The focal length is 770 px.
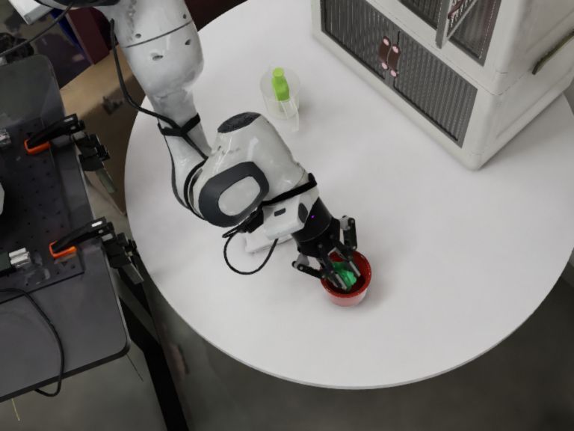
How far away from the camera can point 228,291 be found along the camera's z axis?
1442mm

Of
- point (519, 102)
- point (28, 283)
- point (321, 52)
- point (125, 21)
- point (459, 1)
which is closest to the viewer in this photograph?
point (459, 1)

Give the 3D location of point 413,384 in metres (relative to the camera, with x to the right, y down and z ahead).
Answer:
(0.343, 0.456, 2.085)

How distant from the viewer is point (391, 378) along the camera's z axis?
1.35 m

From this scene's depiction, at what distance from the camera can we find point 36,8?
174.6 cm

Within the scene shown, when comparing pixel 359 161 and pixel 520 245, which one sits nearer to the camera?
pixel 520 245

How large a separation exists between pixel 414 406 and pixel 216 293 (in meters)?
0.86

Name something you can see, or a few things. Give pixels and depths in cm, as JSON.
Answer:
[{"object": "green toy", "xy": [278, 74], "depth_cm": 147.8}, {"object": "clamp", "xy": [91, 162], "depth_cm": 141.9}]

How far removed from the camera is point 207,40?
168.0 centimetres

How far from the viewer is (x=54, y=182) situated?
129.8 cm

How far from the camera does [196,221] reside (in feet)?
4.94

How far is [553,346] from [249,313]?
3.477ft

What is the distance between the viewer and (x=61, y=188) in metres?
1.30

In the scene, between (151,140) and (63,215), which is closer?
(63,215)

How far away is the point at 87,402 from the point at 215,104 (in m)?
0.99

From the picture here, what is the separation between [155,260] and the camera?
1.48 metres

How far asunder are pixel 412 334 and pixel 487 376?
79.5 centimetres

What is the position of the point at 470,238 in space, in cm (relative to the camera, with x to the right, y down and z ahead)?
(34.6, 4.3, 145.1)
